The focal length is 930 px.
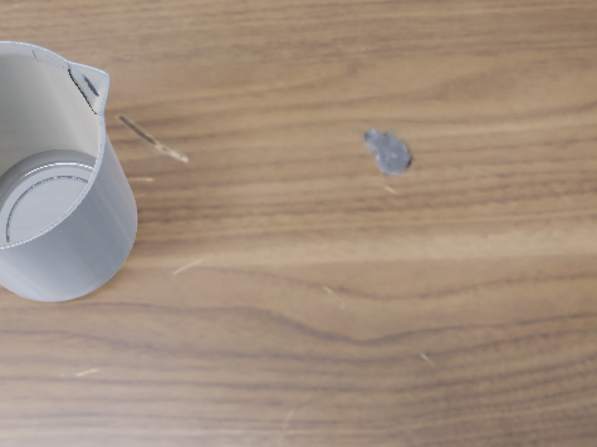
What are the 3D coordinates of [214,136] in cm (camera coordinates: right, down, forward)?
(-3.7, -3.9, 41.1)

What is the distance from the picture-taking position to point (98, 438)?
1.216ft

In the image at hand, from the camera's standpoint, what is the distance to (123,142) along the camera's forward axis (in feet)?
1.346

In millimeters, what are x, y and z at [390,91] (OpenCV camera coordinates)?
(41, -59, 417)

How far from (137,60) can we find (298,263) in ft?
0.398

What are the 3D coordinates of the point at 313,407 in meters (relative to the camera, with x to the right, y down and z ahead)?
(0.006, 0.074, 0.374)

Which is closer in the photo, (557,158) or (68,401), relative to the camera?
(68,401)

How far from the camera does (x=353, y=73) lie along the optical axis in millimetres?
420

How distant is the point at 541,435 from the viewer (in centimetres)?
37.1

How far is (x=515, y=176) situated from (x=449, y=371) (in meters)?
0.090

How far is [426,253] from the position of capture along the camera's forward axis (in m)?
0.394

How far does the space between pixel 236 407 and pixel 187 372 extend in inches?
0.97

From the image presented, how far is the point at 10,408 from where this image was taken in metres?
0.374

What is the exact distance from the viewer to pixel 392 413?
373 millimetres

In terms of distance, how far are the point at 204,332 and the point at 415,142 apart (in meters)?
0.123

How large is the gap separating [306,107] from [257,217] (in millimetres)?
56

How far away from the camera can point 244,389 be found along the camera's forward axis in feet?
1.235

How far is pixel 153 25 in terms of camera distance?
42.8cm

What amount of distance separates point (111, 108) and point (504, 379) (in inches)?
8.10
